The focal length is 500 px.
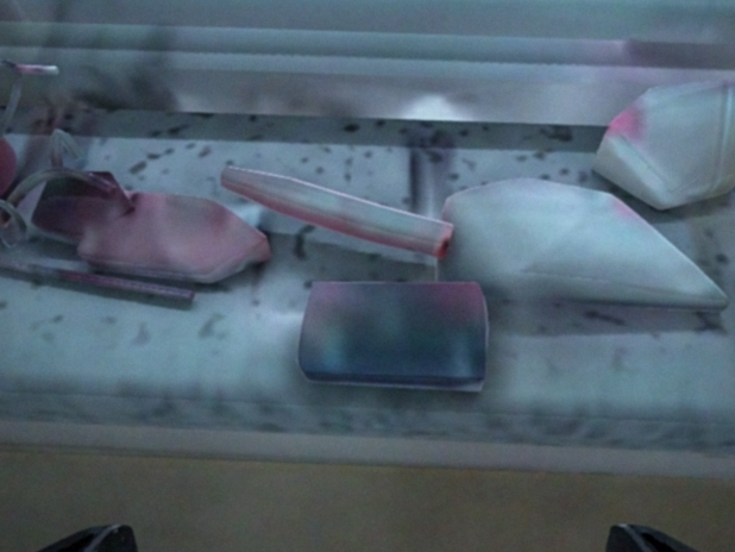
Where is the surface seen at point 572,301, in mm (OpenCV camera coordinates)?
(70, 10, 163)

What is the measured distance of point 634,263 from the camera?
0.504 feet

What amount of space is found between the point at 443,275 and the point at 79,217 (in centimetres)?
12.9

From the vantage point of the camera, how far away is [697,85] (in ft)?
0.596

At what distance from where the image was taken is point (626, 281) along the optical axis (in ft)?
0.504

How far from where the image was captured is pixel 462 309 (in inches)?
5.93

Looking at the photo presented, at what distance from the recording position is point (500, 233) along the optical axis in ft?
0.524

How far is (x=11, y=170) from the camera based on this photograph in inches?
8.21

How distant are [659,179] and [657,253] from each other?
4.1 centimetres

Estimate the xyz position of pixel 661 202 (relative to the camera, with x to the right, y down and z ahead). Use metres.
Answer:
(0.112, -0.026, 0.183)

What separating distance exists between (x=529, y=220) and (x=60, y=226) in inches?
6.37

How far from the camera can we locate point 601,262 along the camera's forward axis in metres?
0.154

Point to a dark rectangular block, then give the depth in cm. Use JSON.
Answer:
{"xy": [374, 340], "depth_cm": 14.9}

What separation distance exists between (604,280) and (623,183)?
0.058 meters

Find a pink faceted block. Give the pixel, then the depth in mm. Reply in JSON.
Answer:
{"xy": [94, 224], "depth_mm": 184}

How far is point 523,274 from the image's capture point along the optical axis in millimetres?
154
